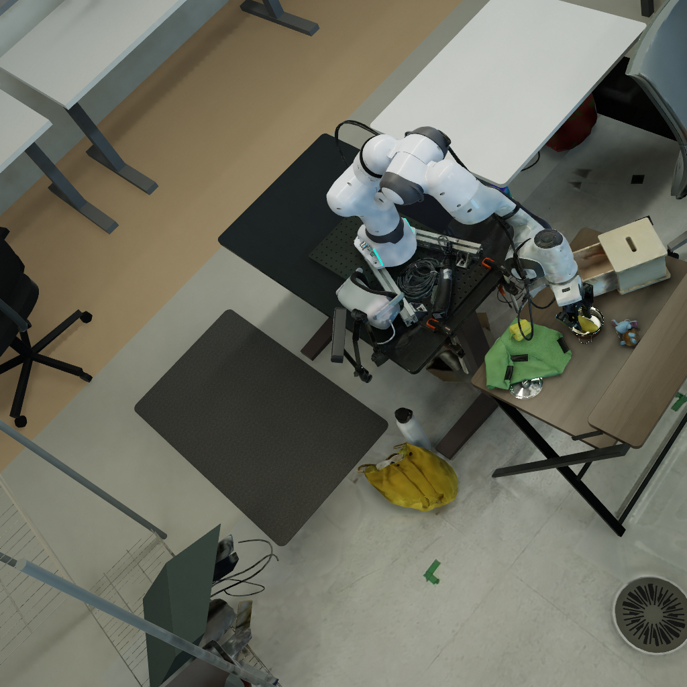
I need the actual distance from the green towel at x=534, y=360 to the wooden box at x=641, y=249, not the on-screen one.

Around 1.4 ft, point to point.

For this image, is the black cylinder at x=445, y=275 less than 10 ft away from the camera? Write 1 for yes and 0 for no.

1

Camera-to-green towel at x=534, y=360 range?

8.0 ft or so.

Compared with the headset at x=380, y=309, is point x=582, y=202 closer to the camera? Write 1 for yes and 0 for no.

0

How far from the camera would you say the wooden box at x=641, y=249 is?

Approximately 7.9 ft.

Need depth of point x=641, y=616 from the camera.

8.7 ft, roughly.

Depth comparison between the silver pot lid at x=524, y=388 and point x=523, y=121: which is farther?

Point x=523, y=121 sits farther back.

